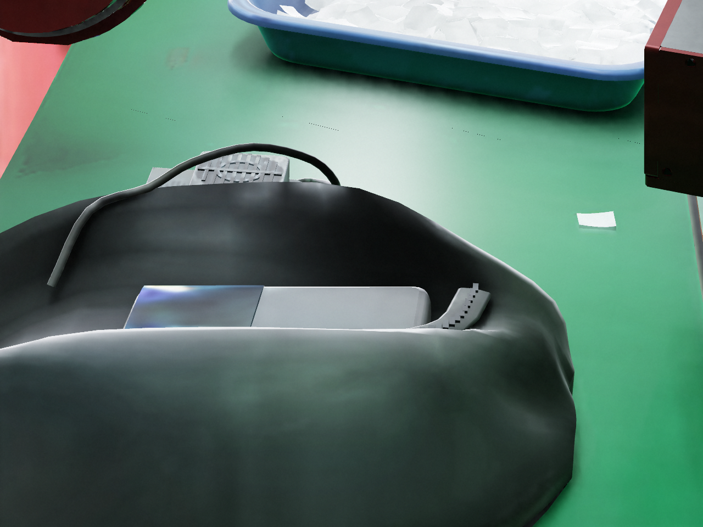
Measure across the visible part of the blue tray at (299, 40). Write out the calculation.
True size ≈ 21.7 cm
Opposite edges: (246, 22), (638, 91)
Size in pixels = sqrt((638 - 246)^2 + (91 - 22)^2) = 398 px
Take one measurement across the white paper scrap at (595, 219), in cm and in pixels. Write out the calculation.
True size ≈ 1.8 cm
Opposite edges: (578, 221), (614, 218)
Size in pixels = sqrt((614 - 578)^2 + (221 - 218)^2) = 36 px
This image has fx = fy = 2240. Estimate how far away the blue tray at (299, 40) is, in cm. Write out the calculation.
Depth = focal length * true size / size in pixels = 2240 * 21.7 / 398 = 122.1 cm
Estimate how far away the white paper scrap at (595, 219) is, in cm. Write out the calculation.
Depth = focal length * true size / size in pixels = 2240 * 1.8 / 36 = 112.0 cm
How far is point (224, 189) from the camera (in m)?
0.948
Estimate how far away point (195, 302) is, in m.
0.905
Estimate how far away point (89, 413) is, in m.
0.807
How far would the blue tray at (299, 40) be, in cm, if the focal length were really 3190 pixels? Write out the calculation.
Depth = focal length * true size / size in pixels = 3190 * 21.7 / 398 = 173.9 cm
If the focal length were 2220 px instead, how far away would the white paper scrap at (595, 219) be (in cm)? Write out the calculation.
Depth = focal length * true size / size in pixels = 2220 * 1.8 / 36 = 111.0 cm
